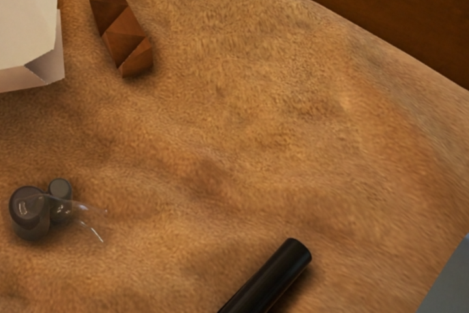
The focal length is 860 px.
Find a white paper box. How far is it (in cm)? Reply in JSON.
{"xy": [14, 15], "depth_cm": 45.7}
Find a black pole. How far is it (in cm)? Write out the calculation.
Position in the image: (283, 276)
Edges: (254, 273), (280, 297)
Span in pixels = sqrt((280 - 254)**2 + (297 - 273)**2) = 35 px
True span ~ 1.7 cm
Distance from the camera = focal length * true span / span in pixels = 860 * 1.7 / 35 = 41.8 cm
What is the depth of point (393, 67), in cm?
53.6
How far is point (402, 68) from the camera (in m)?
0.536
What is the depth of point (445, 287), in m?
0.358
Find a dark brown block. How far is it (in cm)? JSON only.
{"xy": [131, 51], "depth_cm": 52.3}
